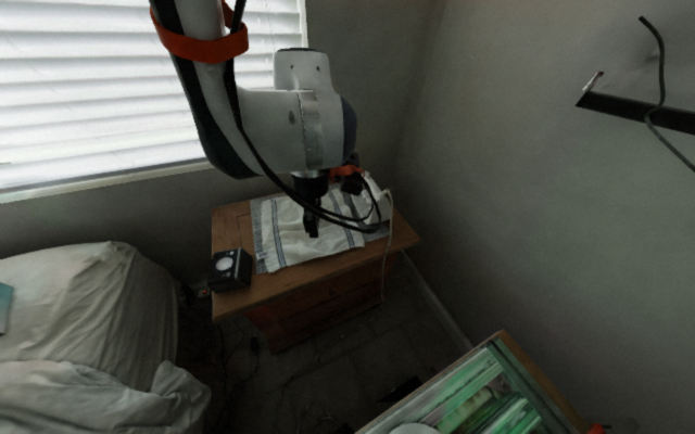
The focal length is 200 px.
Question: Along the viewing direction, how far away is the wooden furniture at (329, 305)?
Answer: Roughly 870 millimeters.

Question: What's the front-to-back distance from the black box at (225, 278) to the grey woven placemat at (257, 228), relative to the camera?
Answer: Roughly 193 millimeters.

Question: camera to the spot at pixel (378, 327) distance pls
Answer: Roughly 1074 millimeters.

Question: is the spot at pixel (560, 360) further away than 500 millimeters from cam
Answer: Yes.

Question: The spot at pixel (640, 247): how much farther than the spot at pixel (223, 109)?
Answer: Roughly 258 millimeters.

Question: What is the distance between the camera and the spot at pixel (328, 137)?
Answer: Roughly 228 millimeters.

